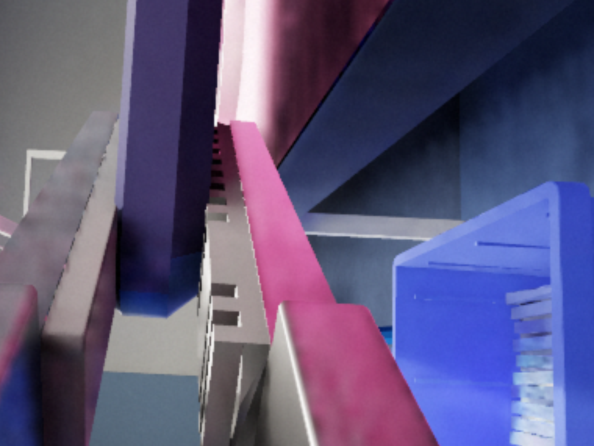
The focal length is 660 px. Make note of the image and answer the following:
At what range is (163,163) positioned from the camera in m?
0.063

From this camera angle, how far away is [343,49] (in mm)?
149

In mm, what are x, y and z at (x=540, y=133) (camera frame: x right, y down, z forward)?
(516, -188, 1585)

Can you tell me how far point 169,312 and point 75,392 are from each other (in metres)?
0.026

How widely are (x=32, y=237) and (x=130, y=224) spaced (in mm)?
11

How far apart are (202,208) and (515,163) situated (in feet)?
5.568

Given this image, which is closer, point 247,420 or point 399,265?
point 247,420

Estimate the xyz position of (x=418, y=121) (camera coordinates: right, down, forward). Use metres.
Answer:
(0.031, -0.026, 0.188)

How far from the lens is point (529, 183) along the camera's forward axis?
1610mm

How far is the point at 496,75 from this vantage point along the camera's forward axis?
1.818 m

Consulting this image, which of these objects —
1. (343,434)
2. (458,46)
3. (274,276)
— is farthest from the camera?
(458,46)

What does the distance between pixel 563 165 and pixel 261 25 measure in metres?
1.289

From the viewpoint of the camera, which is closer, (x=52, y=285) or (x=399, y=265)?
(x=52, y=285)

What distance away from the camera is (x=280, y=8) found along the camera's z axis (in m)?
0.254

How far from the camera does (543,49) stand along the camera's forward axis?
1607 millimetres

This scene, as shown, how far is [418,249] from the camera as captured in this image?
92.7 centimetres

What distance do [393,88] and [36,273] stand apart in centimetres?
12.6

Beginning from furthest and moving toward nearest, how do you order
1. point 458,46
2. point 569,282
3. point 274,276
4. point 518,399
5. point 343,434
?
point 518,399
point 569,282
point 458,46
point 274,276
point 343,434

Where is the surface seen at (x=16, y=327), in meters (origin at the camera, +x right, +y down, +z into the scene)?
(-0.016, 0.006, 0.035)

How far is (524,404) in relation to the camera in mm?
957

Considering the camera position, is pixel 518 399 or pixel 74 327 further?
pixel 518 399

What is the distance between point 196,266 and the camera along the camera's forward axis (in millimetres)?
67

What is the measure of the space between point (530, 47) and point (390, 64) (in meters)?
1.632
